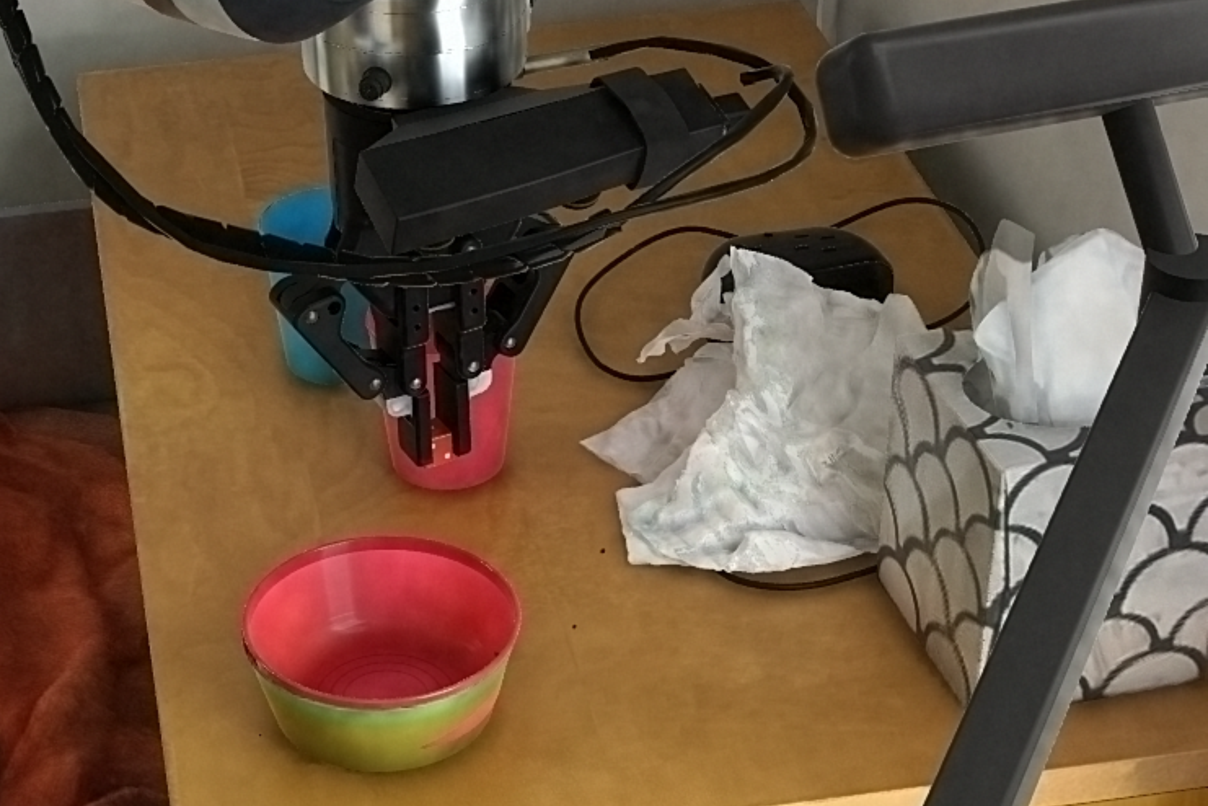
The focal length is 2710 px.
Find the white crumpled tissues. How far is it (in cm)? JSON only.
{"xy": [802, 428], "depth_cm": 129.3}
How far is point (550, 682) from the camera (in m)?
1.213
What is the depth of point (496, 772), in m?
1.163
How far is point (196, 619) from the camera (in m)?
1.265
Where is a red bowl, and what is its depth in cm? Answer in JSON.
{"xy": [330, 635], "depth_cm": 123.3}
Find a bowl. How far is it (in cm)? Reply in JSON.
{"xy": [405, 728], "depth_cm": 114.1}
